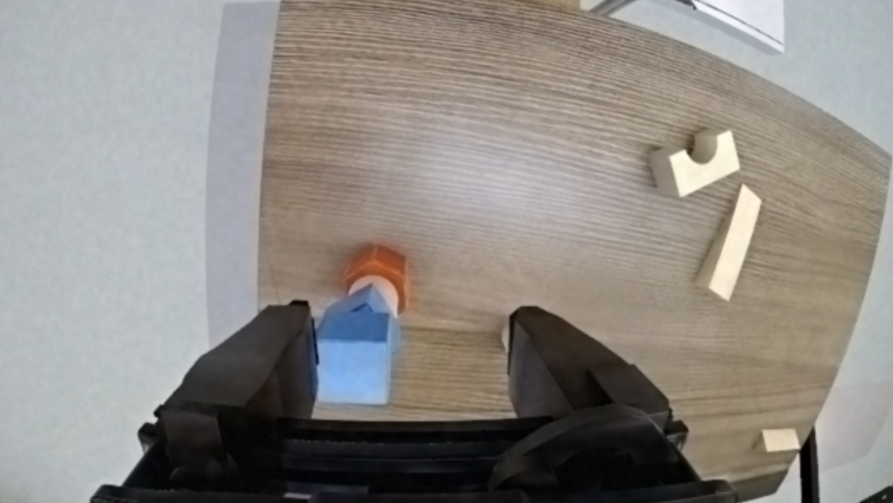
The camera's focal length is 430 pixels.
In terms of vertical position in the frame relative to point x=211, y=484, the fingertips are further up.
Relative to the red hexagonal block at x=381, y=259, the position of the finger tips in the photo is lower.
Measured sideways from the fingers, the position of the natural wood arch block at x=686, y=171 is 0.182m to the right.
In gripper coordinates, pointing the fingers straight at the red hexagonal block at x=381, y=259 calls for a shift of 0.017m to the left and 0.015m down.
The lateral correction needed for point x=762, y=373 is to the right.
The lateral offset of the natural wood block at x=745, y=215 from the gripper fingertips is 0.267m to the right.
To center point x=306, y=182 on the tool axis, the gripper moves 0.067m to the left and 0.028m up.
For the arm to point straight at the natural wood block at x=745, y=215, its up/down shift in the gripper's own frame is 0.015m up.
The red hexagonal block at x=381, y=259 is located 0.142m from the end effector's fingertips.
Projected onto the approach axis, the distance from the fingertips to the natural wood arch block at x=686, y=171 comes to 0.145m.
